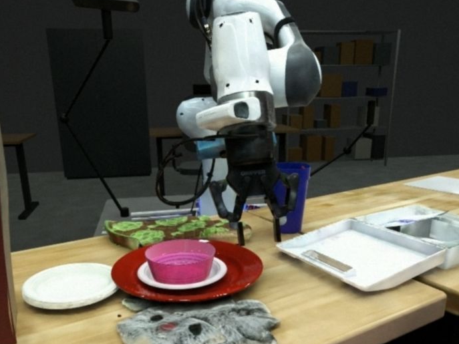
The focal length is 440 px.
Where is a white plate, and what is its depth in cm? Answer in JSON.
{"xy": [218, 269], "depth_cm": 76.8}
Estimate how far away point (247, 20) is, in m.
0.638
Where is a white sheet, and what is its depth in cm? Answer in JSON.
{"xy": [427, 184], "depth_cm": 144.1}
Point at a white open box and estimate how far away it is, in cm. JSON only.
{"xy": [374, 246], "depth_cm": 87.2}
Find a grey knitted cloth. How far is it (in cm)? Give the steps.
Position in the image: (192, 330)
Edge pixels: (121, 337), (273, 335)
Size in the image = √((273 - 121)² + (337 - 335)²) = 152 px
Actual size ≈ 20.2 cm
Depth = focal length · actual size / size in the image = 440 · 20.2 / 152 = 58.5 cm
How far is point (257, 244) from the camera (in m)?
0.929
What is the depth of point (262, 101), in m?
0.640
